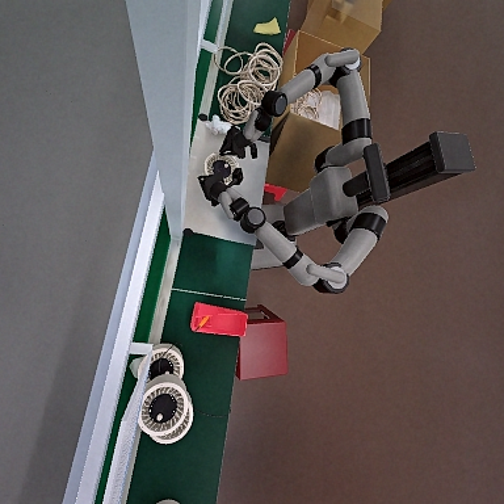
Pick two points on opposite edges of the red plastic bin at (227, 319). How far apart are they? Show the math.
Actual size ≈ 10.0 cm
Edges: (217, 333), (222, 307)
Size in pixels = √((222 - 217)² + (333 - 307)²) = 26 px
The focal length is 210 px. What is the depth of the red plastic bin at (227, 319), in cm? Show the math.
Distance = focal length × actual size / size in pixels = 210 × 10.0 / 26 = 80.8 cm
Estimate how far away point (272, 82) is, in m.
0.978
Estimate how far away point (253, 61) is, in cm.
93.5
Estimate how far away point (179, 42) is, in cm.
13.6
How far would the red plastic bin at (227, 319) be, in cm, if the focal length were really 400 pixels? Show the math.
Distance = focal length × actual size / size in pixels = 400 × 10.0 / 26 = 153.8 cm
